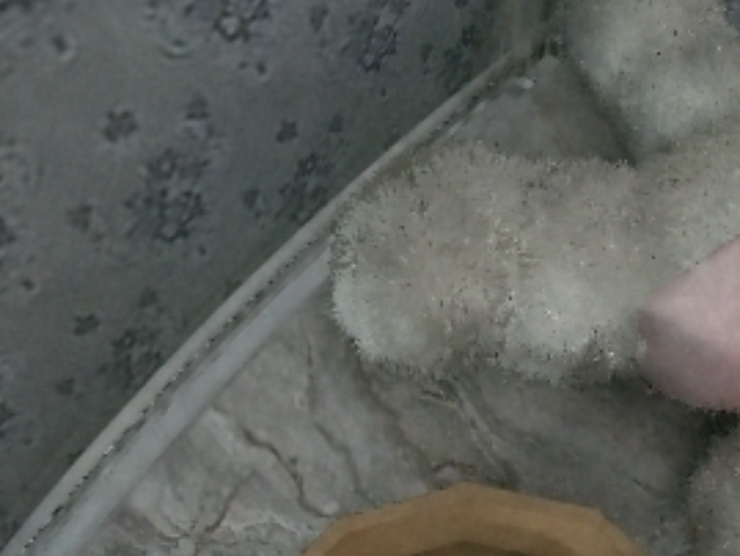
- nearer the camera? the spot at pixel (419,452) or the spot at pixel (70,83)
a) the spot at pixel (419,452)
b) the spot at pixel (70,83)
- b
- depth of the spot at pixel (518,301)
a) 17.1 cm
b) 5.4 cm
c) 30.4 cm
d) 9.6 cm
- a
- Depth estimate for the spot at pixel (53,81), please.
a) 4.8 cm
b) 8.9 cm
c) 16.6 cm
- c
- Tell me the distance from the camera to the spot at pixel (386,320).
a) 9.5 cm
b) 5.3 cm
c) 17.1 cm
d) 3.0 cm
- c
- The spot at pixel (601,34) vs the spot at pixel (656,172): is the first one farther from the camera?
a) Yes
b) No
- a
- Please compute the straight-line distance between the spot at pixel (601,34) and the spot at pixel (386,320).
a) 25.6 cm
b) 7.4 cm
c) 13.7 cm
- c
